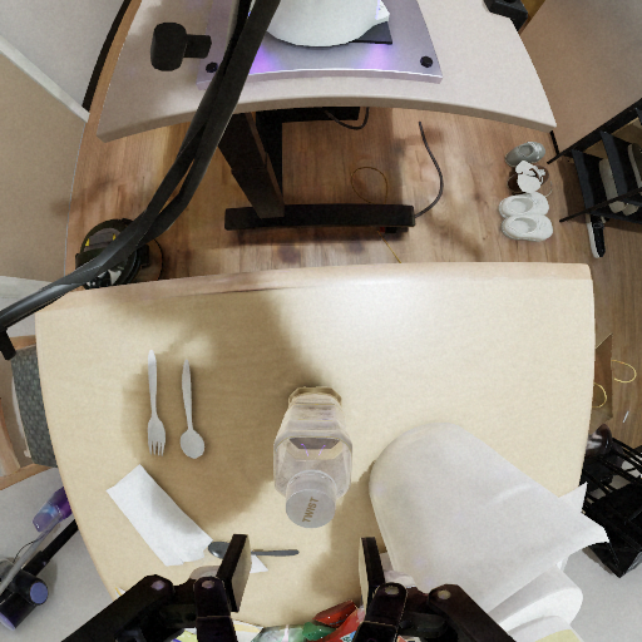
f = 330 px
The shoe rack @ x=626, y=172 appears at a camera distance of 0.772 m.
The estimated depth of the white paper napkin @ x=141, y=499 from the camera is 0.383 m.
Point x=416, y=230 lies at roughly 1.142 m from the camera.
